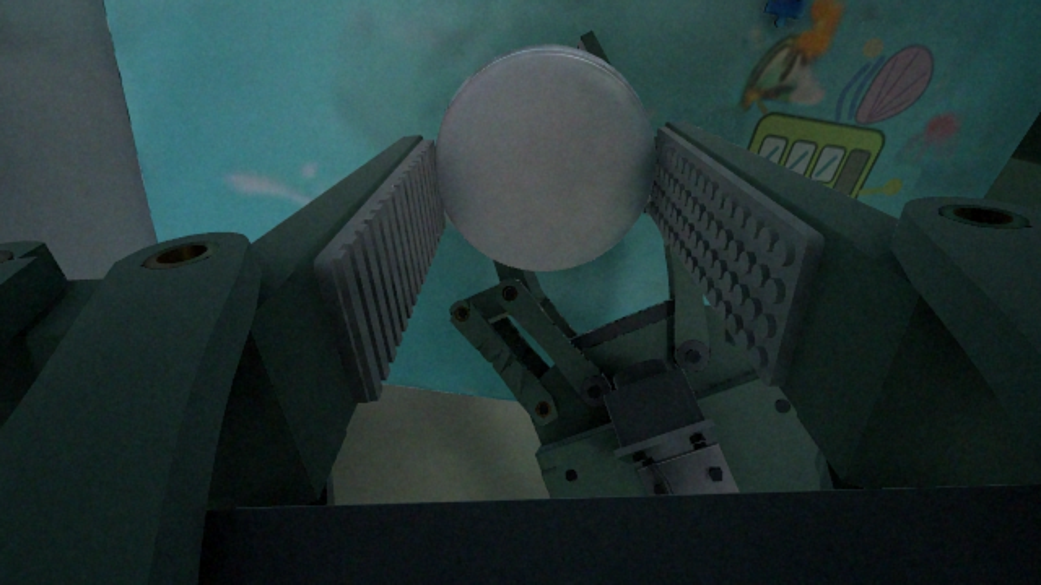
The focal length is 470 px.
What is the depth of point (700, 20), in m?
0.218
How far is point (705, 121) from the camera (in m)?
0.240
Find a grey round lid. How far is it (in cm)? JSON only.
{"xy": [539, 187], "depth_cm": 11.2}
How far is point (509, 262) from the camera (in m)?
0.122
